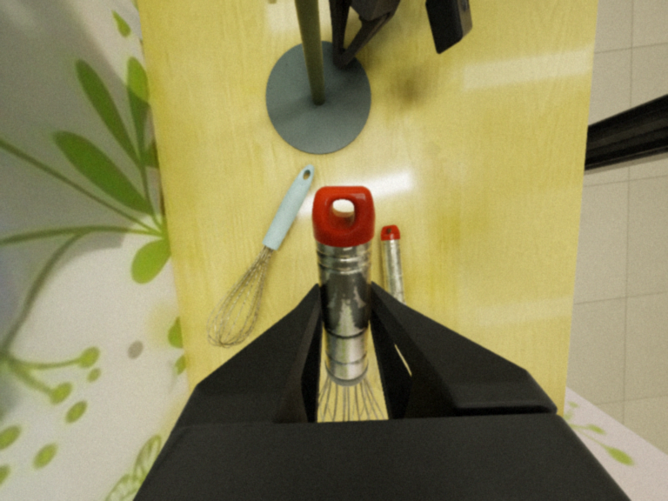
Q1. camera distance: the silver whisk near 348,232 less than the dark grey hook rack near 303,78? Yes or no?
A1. yes

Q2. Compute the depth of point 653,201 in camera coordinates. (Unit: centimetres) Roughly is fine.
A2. Roughly 103 centimetres from the viewpoint.

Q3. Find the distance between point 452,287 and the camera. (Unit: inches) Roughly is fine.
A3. The camera is 12 inches from point 452,287.

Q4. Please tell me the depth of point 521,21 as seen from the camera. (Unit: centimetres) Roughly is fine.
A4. Its depth is about 27 centimetres.

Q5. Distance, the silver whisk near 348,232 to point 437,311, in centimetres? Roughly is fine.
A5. Just about 30 centimetres.

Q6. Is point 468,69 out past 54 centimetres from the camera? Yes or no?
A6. no

